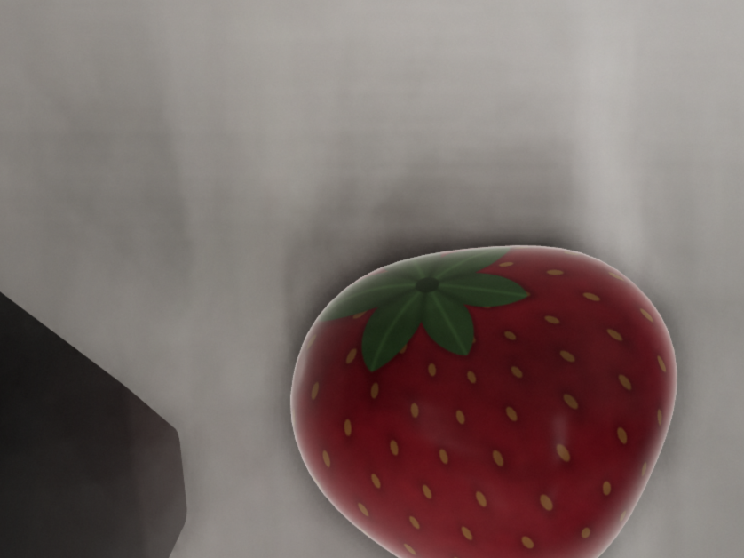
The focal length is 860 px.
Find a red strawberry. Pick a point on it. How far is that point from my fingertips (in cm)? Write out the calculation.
Where the fingertips would meet: at (498, 469), depth ≈ 10.0 cm
Red strawberry: at (490, 375), depth ≈ 9.8 cm
Forward = object depth − fingertip depth = 9.8 − 10.0 = -0.2 cm
Right of the fingertips ≈ -0.1 cm
Down from the fingertips ≈ -1.1 cm
Total distance = √(forward² + right² + down²) = √((-0.2)² + (-0.1)² + (-1.1)²) = 1.1 cm
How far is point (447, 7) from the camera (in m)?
0.13
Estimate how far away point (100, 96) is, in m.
0.13
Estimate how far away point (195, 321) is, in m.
0.13
